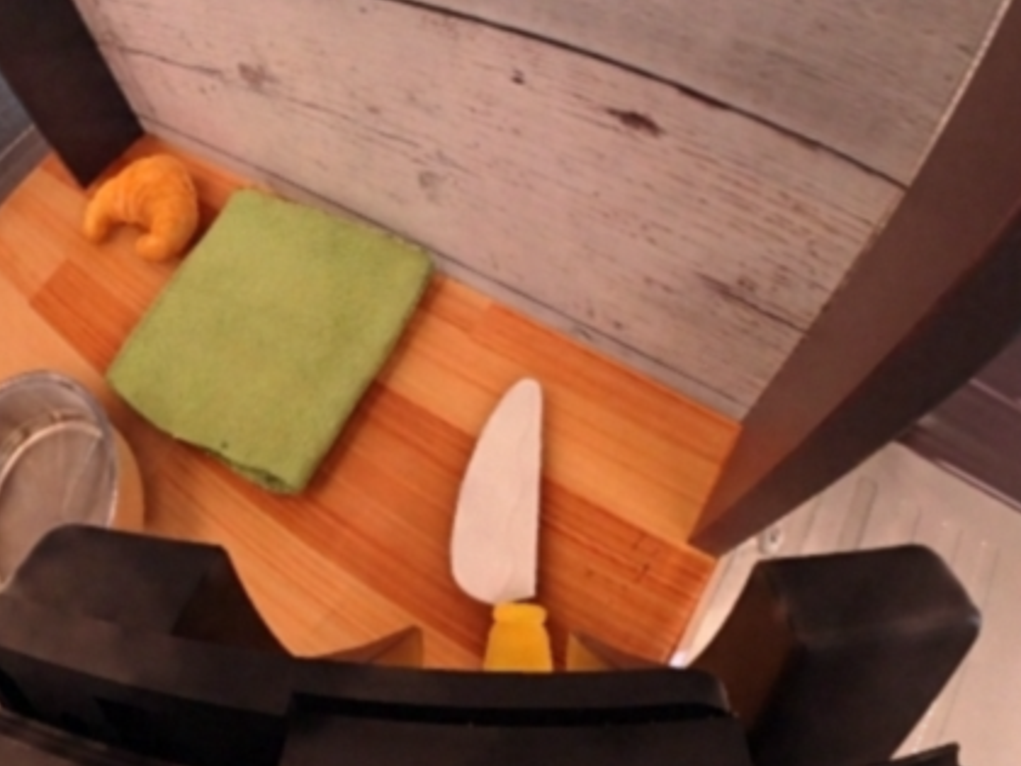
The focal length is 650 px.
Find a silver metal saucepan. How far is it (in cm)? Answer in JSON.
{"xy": [8, 441], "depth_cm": 20.8}
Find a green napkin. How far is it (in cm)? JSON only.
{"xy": [273, 380], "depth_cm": 21.6}
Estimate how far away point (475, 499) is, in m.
0.195
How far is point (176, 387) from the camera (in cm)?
21.6
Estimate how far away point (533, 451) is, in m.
0.202
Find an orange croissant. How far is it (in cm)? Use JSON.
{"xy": [144, 193], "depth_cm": 24.8}
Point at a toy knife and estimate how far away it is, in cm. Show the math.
Position in the image: (497, 550)
Edges: (454, 528), (536, 525)
Apparent size = √((536 − 454)² + (528 − 525)²) = 82 px
Actual size ≈ 2.5 cm
Distance = focal length × actual size ÷ apparent size = 650 × 2.5 ÷ 82 = 19.8 cm
